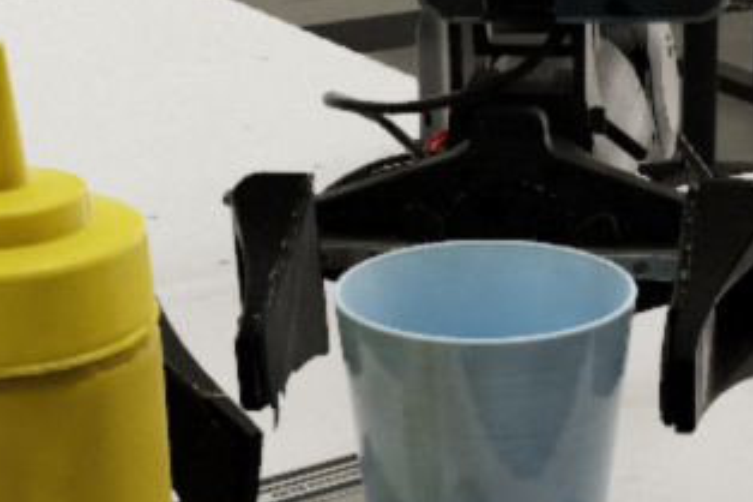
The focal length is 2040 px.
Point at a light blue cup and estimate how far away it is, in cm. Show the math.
Position in the image: (483, 399)
Edge pixels: (354, 437), (618, 437)
Size in pixels = 618 − 354 = 264 px
Physical size ≈ 6.4 cm
Depth = focal length × physical size ÷ size in pixels = 2040 × 6.4 ÷ 264 = 49.5 cm
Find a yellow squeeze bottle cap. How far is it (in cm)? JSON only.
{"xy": [75, 284], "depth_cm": 40.0}
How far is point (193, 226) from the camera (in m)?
0.964
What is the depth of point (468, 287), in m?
0.542
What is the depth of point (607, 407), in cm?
49.3
